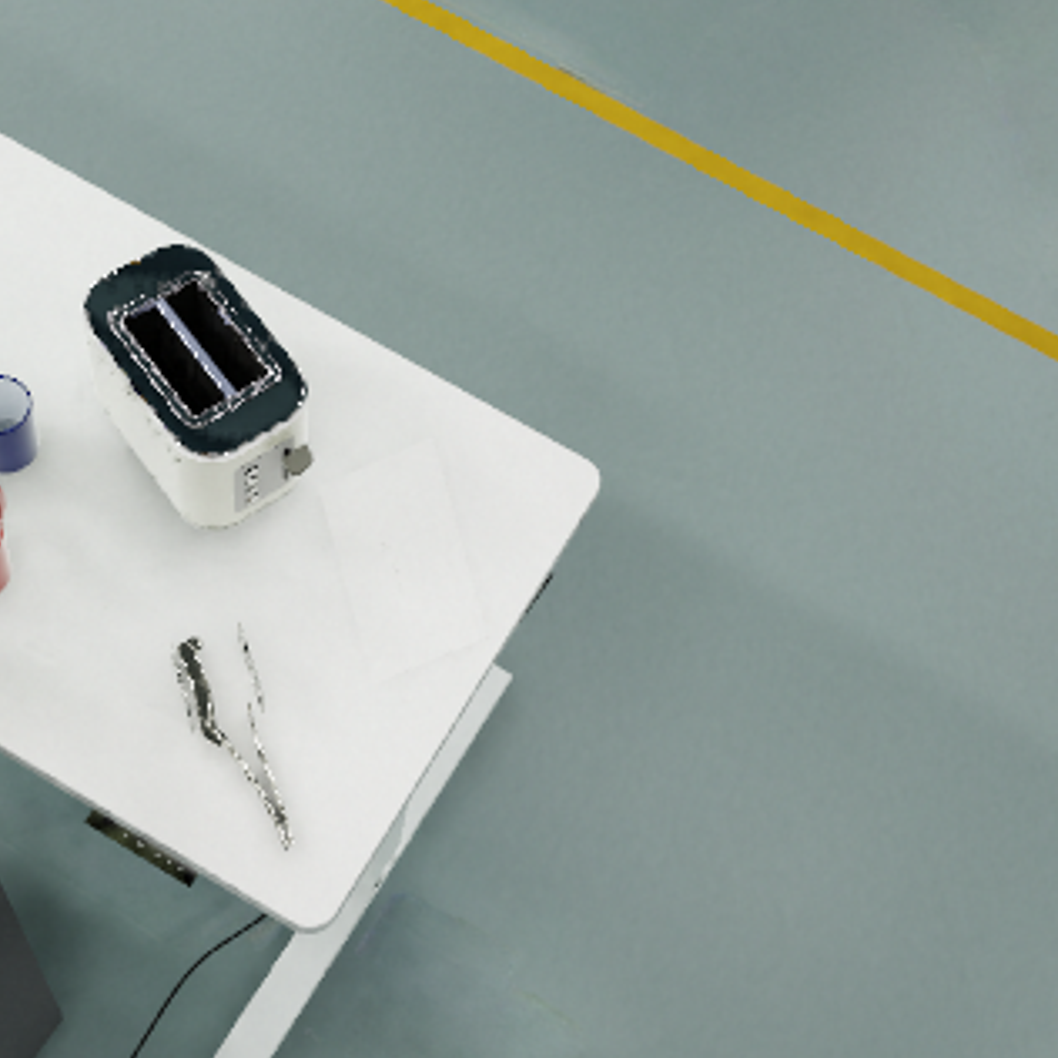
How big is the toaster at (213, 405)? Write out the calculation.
Actual size: about 29.7 cm
Endpoints: (115, 271), (282, 498)
Apparent size = sqrt((282 - 115)^2 + (498 - 271)^2) = 282 px
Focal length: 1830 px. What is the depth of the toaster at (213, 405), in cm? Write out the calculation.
Depth = focal length * actual size / apparent size = 1830 * 29.7 / 282 = 192.7 cm
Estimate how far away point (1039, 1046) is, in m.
2.59
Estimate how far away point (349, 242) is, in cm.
314.4
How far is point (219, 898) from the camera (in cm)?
253.4
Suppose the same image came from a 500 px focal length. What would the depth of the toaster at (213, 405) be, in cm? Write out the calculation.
Depth = focal length * actual size / apparent size = 500 * 29.7 / 282 = 52.7 cm
